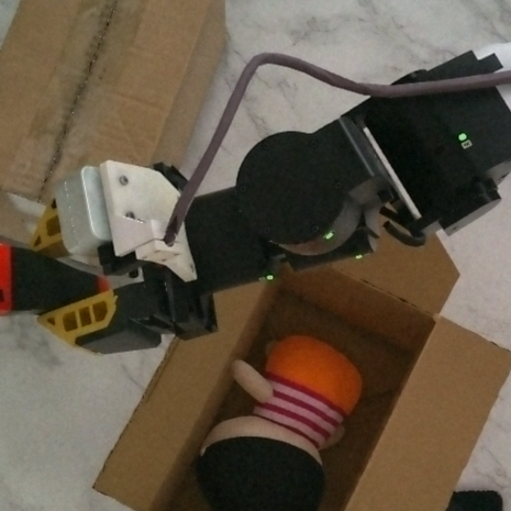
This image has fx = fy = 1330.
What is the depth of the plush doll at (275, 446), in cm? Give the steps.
Real span ≈ 8.9 cm
Opposite edges: (217, 425), (321, 463)
Apparent span = √((321 - 217)² + (463 - 425)²) = 111 px
Depth = focal length · real span / apparent span = 1330 · 8.9 / 111 = 106.6 cm
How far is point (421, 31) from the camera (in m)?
1.211
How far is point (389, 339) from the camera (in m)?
1.138
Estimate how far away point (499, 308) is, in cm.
117.2
